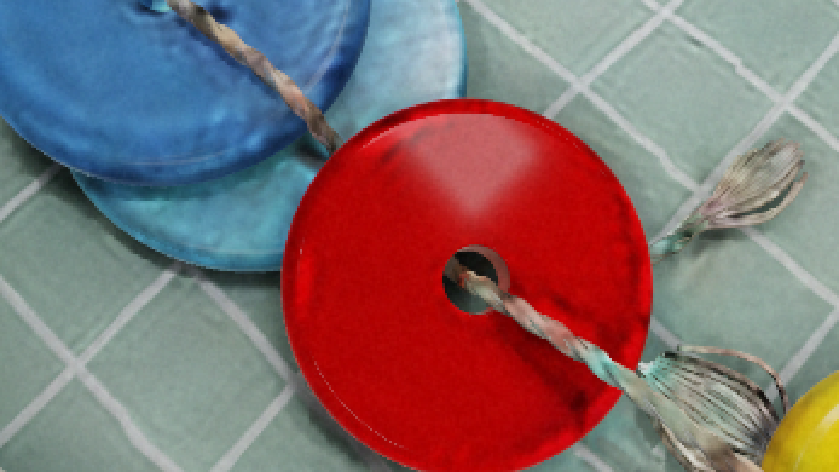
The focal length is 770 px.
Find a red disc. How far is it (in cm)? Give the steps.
Pixel: (429, 175)
Endpoints: (281, 288), (652, 288)
Size in pixels = 652 − 281 = 371 px
Real size ≈ 9.3 cm
Distance = focal length × real size ÷ size in pixels = 770 × 9.3 ÷ 371 = 19.3 cm
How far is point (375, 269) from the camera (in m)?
0.188
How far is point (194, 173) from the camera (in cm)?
19.6
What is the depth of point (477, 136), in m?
0.197
